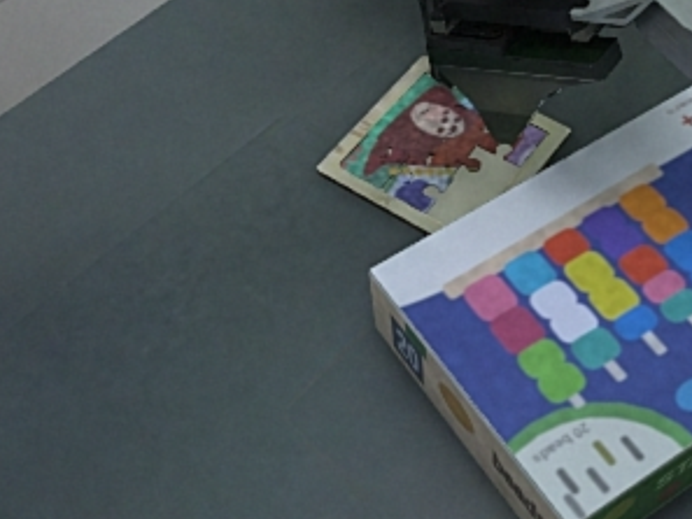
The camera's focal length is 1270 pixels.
Depth to the stacking toy box at 572,275, please. A rough figure will do.
The stacking toy box at 572,275 sits about 63 cm away.
How far away does point 555,250 sit from the point where this was shot? A rough figure will do.
Roughly 63 cm from the viewpoint.
Given point 280,506 and point 80,164, return the one closer to the camera.
Point 280,506 is closest.
Could you estimate how far point 401,329 is from the camera? A rough figure will do.
64 cm, roughly.
